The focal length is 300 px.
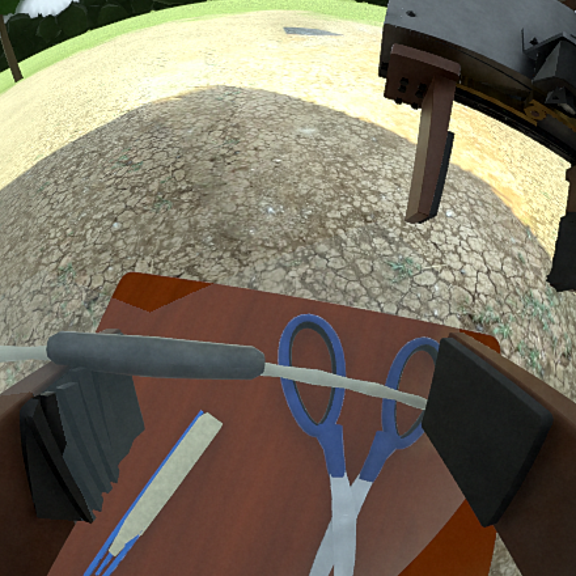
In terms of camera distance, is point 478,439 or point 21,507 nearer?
point 21,507

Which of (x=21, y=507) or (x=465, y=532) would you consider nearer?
(x=21, y=507)

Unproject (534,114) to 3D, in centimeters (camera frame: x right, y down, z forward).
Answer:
(10.5, -8.0, 8.4)

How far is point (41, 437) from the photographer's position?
0.095ft

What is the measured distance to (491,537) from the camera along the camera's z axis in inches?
3.69

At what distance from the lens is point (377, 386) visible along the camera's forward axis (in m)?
0.066

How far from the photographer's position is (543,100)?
0.248 feet

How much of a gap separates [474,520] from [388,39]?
0.760 ft

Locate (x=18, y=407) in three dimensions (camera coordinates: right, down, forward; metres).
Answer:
(-0.039, 0.016, 0.028)

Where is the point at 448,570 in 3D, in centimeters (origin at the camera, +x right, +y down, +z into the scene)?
(8.3, 13.9, 8.7)

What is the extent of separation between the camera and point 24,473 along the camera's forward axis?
0.026 meters

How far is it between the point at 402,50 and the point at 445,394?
0.392ft

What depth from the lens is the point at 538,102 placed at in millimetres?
76

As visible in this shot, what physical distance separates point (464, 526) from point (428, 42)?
0.735 feet

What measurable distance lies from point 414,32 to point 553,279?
0.401ft

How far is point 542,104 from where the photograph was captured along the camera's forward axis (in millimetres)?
76

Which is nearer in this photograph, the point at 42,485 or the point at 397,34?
the point at 42,485

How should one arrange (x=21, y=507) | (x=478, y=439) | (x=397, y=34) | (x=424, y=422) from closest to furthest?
(x=21, y=507), (x=478, y=439), (x=424, y=422), (x=397, y=34)

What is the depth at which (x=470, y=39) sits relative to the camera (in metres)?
0.076

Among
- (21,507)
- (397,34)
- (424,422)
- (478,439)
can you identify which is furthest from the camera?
(397,34)

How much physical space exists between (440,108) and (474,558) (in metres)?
0.211

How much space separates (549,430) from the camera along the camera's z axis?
2.9 centimetres

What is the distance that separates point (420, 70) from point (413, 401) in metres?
0.120
